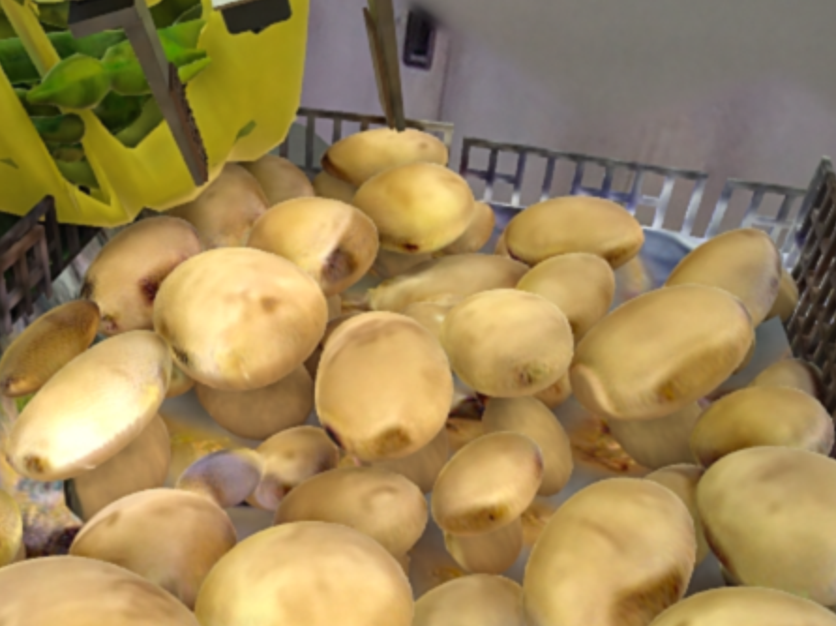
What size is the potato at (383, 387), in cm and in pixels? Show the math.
True size ≈ 6.8 cm
Opposite edges: (315, 387), (453, 387)
Size in pixels = 453 - 315 = 138 px
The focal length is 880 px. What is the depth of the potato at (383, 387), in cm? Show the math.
Distance from the camera = focal length · true size / size in pixels = 880 · 6.8 / 138 = 43.4 cm
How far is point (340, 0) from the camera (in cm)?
146.4
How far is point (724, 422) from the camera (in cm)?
44.0
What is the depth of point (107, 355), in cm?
42.9
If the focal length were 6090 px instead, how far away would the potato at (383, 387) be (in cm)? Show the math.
Distance from the camera = focal length · true size / size in pixels = 6090 · 6.8 / 138 = 300.1 cm
